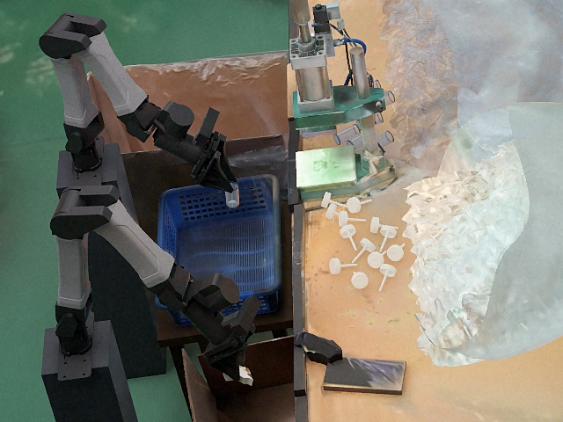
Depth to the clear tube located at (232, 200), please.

around 463 cm

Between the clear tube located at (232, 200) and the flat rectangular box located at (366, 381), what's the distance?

around 72 cm

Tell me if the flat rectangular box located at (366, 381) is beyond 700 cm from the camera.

no

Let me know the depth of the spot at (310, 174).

around 454 cm

